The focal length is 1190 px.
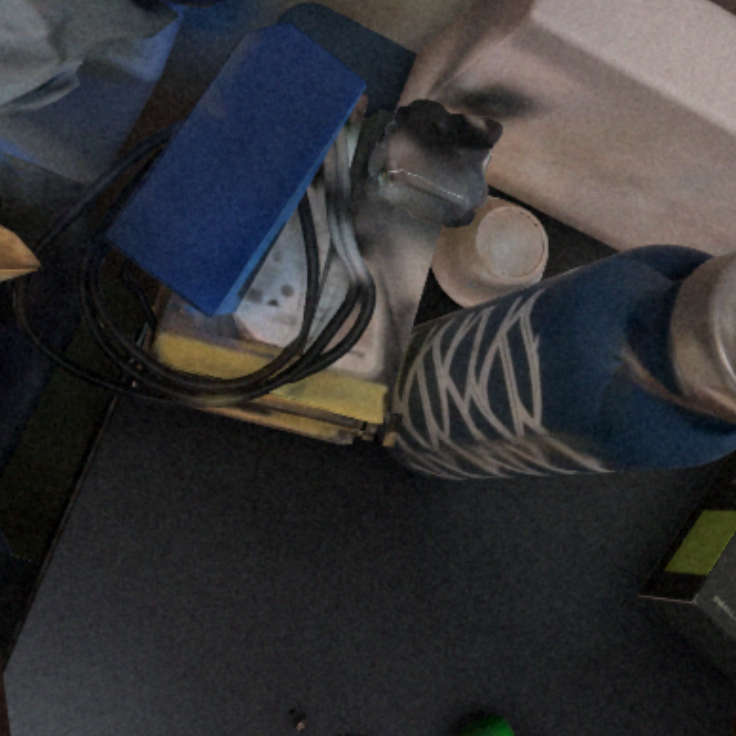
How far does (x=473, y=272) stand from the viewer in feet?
1.788

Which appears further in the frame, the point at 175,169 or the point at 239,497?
the point at 239,497

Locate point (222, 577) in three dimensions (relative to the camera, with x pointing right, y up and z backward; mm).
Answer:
(-64, -92, -527)

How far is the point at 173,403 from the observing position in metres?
0.491

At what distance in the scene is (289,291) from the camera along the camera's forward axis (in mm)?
497

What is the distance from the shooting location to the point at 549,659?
0.578 m

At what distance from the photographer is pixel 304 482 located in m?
0.545

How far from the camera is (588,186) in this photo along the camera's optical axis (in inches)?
21.84

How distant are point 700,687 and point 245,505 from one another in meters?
0.251

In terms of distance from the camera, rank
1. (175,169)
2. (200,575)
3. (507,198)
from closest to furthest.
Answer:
(175,169), (200,575), (507,198)

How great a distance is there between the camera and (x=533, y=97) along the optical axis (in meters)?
0.494

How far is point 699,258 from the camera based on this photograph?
38.0cm

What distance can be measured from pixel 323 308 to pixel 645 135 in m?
0.151

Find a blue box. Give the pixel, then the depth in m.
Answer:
(281, 129), 0.452 m

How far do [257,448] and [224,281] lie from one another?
0.108 meters

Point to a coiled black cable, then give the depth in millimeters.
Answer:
[181, 384], 483 millimeters

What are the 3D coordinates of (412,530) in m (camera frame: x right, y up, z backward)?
(0.021, -0.076, -0.561)

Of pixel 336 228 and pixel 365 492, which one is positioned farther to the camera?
pixel 365 492

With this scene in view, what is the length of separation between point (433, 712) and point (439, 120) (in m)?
0.269
